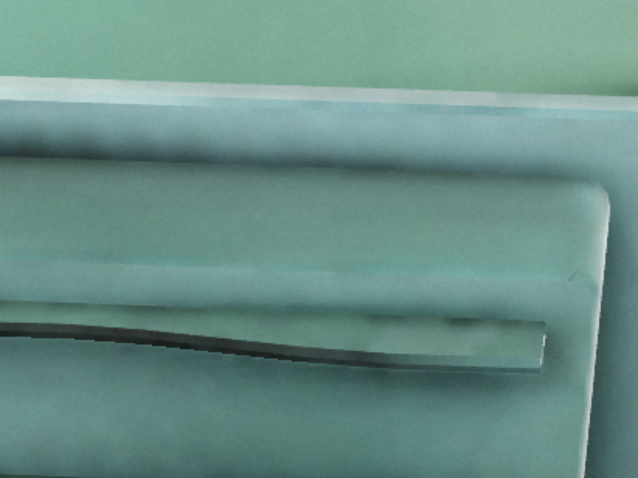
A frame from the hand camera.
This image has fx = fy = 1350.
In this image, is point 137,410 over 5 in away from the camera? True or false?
False.

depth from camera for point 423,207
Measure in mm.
83 mm.

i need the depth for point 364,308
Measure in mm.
78 mm.

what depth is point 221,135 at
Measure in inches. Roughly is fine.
3 in.

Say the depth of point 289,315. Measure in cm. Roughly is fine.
8 cm.

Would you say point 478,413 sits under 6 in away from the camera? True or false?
True.

